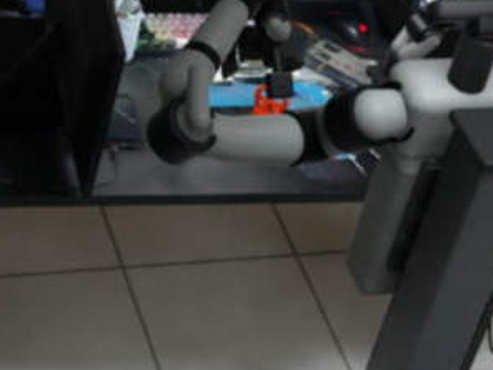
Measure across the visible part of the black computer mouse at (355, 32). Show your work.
True size ≈ 11.0 cm
Edges: (329, 13), (372, 44)
Size in pixels = √((372 − 329)² + (44 − 13)²) = 53 px
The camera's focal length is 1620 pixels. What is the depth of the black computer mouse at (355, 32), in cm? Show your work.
Distance = focal length × true size ÷ size in pixels = 1620 × 11.0 ÷ 53 = 336.2 cm
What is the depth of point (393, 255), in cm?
255.7
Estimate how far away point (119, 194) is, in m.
2.814
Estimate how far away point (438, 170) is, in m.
2.445
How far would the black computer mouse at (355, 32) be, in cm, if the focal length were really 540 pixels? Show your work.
Distance = focal length × true size ÷ size in pixels = 540 × 11.0 ÷ 53 = 112.1 cm
